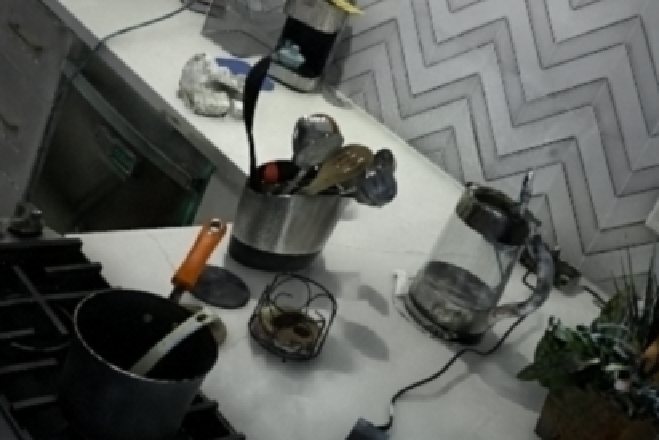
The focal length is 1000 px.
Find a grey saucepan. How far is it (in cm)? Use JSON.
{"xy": [173, 383], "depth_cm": 107.9}
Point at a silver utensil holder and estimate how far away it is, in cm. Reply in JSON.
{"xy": [282, 239], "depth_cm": 164.5}
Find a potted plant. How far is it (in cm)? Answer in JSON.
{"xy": [587, 391], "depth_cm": 147.1}
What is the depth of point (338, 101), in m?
2.638
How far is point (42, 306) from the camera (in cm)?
130.0
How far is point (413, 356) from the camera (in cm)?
161.8
